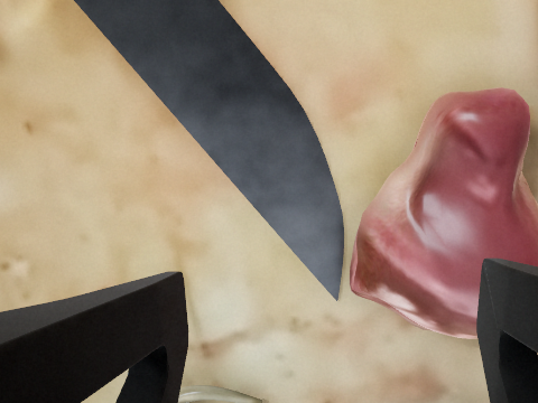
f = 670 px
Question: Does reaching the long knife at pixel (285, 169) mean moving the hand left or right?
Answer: left

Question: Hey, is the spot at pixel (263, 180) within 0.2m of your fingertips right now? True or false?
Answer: true

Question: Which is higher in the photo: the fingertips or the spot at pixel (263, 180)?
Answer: the spot at pixel (263, 180)

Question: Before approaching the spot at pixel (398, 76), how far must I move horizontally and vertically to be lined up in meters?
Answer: right by 0.018m, up by 0.023m

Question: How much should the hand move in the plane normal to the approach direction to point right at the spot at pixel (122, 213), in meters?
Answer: left by 0.061m, down by 0.016m

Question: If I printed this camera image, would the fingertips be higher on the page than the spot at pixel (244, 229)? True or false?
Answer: false

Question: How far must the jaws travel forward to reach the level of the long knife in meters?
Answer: ~0.076m

